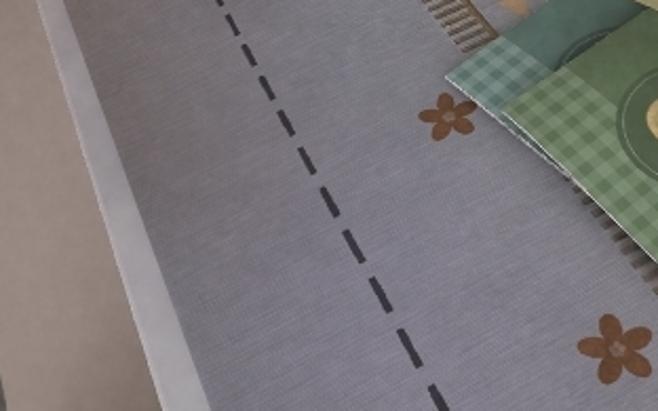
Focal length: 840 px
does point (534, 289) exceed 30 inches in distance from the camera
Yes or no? No
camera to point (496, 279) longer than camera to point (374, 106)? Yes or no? No
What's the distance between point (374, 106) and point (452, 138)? 2.6 inches
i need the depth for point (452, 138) 22.8 inches
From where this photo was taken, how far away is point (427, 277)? 20.8 inches
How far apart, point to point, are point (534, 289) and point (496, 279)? 0.9 inches
